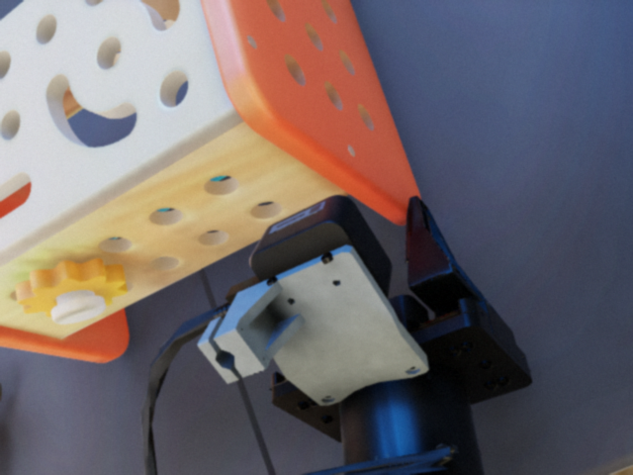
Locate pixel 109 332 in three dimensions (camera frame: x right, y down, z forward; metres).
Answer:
(-0.141, 0.065, 0.469)

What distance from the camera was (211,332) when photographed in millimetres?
245

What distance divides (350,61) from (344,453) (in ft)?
0.68

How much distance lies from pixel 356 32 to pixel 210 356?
0.24m

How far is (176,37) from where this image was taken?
0.946ft

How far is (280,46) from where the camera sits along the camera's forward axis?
0.978 feet

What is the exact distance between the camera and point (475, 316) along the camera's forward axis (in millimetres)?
272

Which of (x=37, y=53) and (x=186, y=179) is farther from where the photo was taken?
(x=37, y=53)

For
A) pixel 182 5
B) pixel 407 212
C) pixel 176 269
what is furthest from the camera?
pixel 176 269

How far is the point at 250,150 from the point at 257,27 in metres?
0.05

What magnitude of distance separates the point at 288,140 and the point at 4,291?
188 millimetres

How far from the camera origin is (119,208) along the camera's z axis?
315 mm

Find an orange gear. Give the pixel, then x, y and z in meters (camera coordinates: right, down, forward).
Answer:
[46,291], at (-0.132, 0.026, 0.338)

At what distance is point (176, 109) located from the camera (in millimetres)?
282

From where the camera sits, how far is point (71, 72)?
0.32 meters

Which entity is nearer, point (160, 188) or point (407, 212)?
point (160, 188)

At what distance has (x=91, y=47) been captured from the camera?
1.034 feet

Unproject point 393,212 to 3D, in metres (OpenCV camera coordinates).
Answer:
(0.039, -0.013, 0.354)
